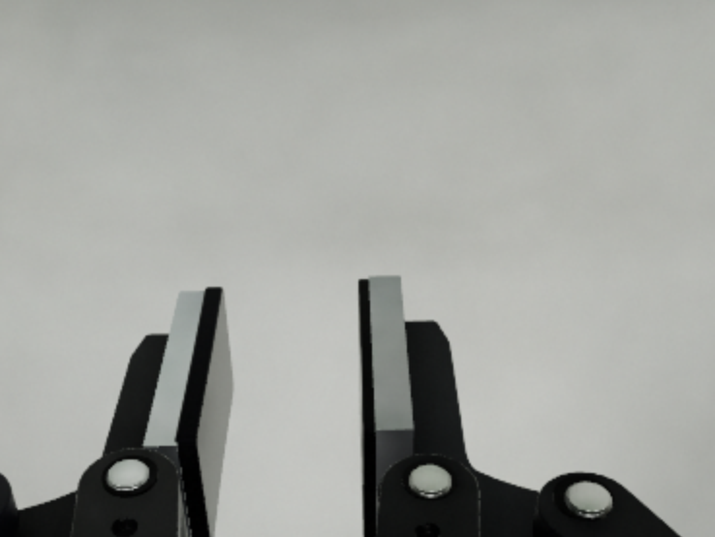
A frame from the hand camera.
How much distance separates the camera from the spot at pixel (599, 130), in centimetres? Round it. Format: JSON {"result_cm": 28}
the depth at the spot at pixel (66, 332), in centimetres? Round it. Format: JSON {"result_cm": 30}
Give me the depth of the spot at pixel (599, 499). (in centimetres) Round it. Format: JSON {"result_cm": 12}
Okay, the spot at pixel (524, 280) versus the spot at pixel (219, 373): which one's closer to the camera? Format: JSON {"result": "spot at pixel (219, 373)"}
